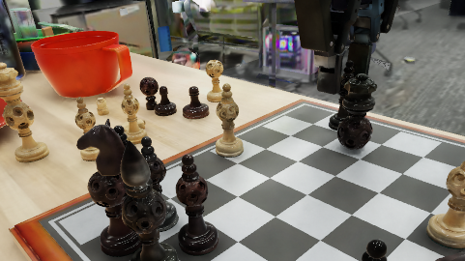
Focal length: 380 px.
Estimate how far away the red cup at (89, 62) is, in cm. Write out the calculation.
True span ≈ 14.1 cm
Edge pixels: (41, 71), (130, 56)
Span in pixels = √((130 − 41)² + (71 − 56)²) = 90 px
Depth = focal length × true span / span in pixels = 380 × 14.1 / 90 = 59.5 cm
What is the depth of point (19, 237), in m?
0.29
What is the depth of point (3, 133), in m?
0.51
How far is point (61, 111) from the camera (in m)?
0.57
